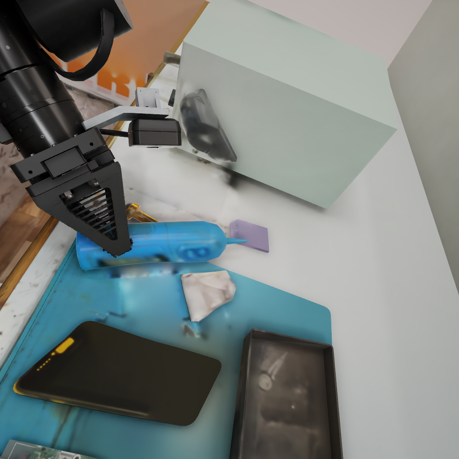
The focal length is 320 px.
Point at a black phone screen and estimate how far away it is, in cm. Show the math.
Location: (93, 374)
Edge pixels: (44, 356), (211, 389)
Apparent size = √((211 − 44)² + (389 − 356)²) = 170 px
Actual size ≈ 13.3 cm
Distance from the camera = focal length × actual size / apparent size = 320 × 13.3 / 170 = 25.0 cm
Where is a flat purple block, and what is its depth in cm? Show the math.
Location: (260, 242)
Edge pixels: (230, 229), (268, 240)
Apparent size = √((268 − 230)² + (240 − 229)²) = 40 px
Actual size ≈ 4.8 cm
Distance from the camera = focal length × actual size / apparent size = 320 × 4.8 / 40 = 38.4 cm
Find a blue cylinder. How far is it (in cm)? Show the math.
Location: (164, 241)
Edge pixels: (160, 221), (163, 262)
Apparent size = √((163 − 160)² + (262 − 221)²) = 41 px
Actual size ≈ 3.9 cm
Distance from the camera = focal length × actual size / apparent size = 320 × 3.9 / 41 = 30.4 cm
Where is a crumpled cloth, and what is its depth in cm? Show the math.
Location: (213, 292)
Edge pixels: (185, 299), (236, 287)
Apparent size = √((236 − 185)² + (299 − 287)²) = 52 px
Actual size ≈ 5.2 cm
Distance from the camera = focal length × actual size / apparent size = 320 × 5.2 / 52 = 32.0 cm
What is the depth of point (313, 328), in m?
0.332
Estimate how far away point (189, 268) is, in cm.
33.4
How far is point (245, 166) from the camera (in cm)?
42.2
